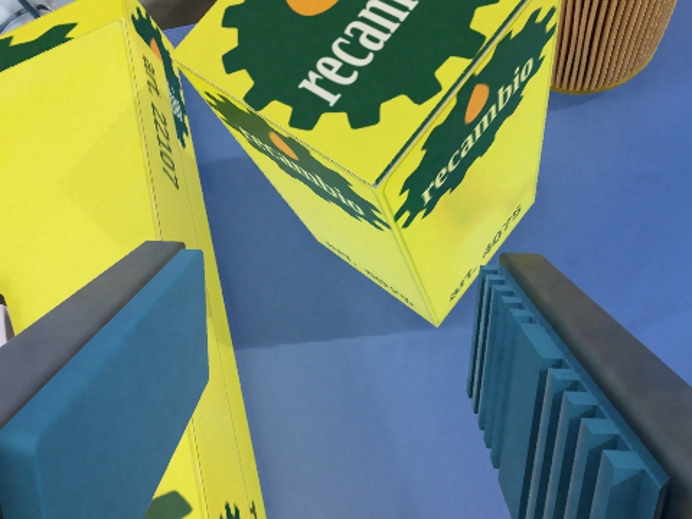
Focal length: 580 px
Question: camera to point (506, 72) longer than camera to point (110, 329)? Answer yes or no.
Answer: yes

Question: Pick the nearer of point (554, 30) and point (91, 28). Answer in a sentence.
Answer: That's point (554, 30).

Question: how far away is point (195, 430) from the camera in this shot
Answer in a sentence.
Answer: The camera is 17.7 cm from point (195, 430).

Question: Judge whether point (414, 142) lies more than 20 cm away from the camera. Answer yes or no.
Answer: no

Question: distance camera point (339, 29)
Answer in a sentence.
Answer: It's 14.3 cm away.

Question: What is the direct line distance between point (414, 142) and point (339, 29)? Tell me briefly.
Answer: Just about 3.8 cm.

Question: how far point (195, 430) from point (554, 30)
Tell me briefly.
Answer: approx 15.5 cm

